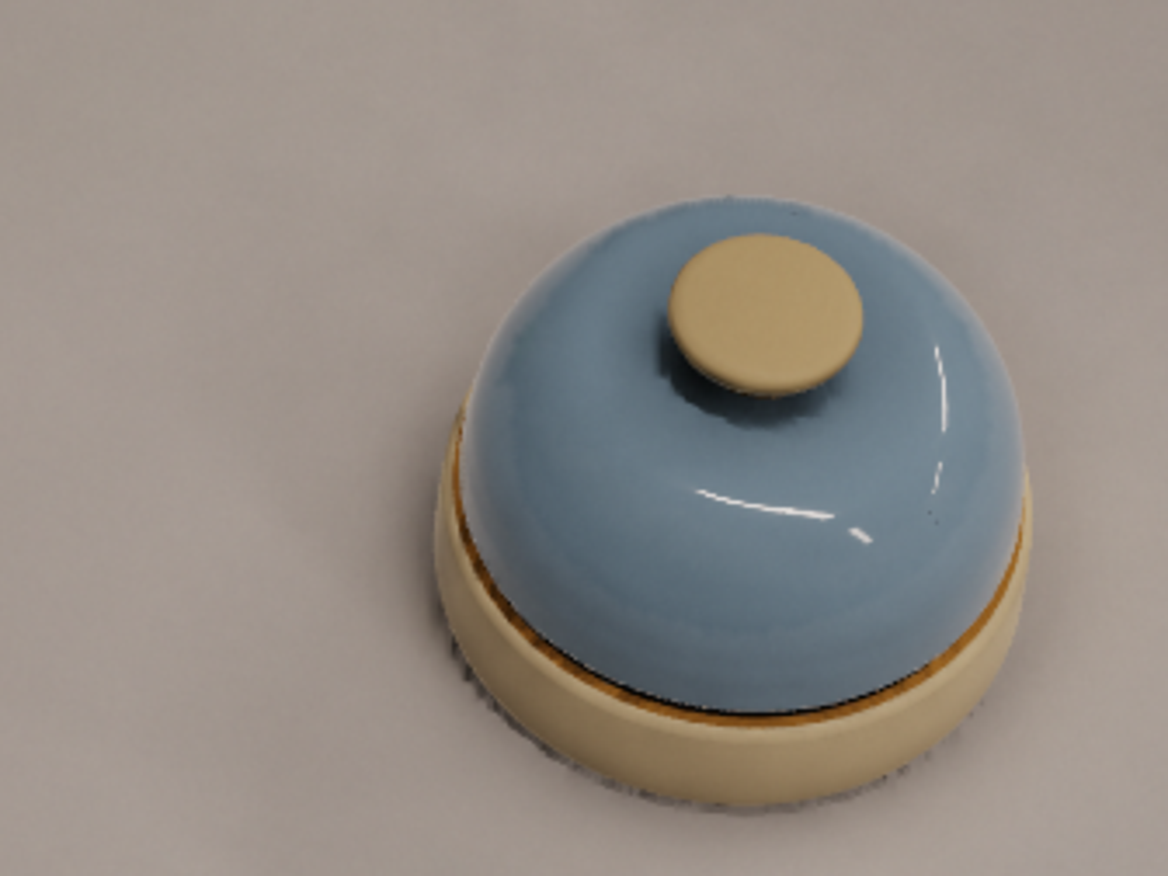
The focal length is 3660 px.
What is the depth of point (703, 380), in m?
0.35
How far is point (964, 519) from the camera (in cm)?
35.3
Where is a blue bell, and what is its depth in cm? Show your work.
Pixel: (665, 401)
Edge pixels: (733, 195), (733, 806)
Apparent size = 806 - 195 = 611 px
Actual size ≈ 6.1 cm
Depth = focal length · actual size / apparent size = 3660 · 6.1 / 611 = 36.5 cm
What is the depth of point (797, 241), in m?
0.35
